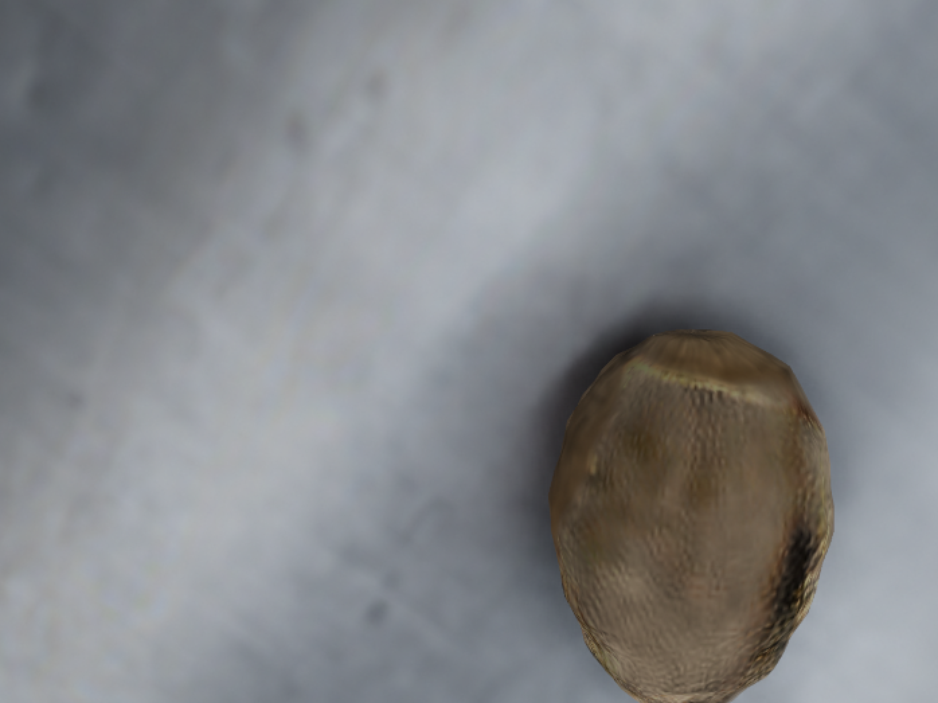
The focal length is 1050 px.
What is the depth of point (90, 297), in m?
0.16
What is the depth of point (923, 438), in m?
0.16
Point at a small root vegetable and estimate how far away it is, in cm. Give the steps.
Location: (729, 485)
Edge pixels: (552, 534), (834, 509)
Size in pixels = √((834 − 552)² + (534 − 509)²) = 283 px
Real size ≈ 3.6 cm
Distance = focal length × real size ÷ size in pixels = 1050 × 3.6 ÷ 283 = 13.4 cm
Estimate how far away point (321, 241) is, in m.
0.16
